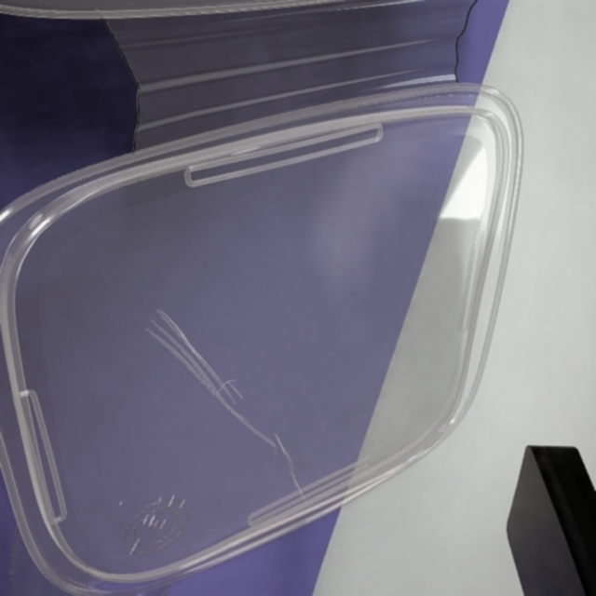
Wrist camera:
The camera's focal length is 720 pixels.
[request] Gripper aimed at the spot at pixel (x=494, y=62), within 45 millimetres? Answer in JSON.
[reply] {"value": false}
[request] How far do the fingertips need to slide left or right to match up with the spot at pixel (x=481, y=501)? Measure in millimeters. Answer in JSON. Positive means left.
[reply] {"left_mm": -88}
[request] The spot at pixel (x=70, y=127) closer than 60 millimetres to the fingertips? Answer in JSON.
[reply] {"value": false}
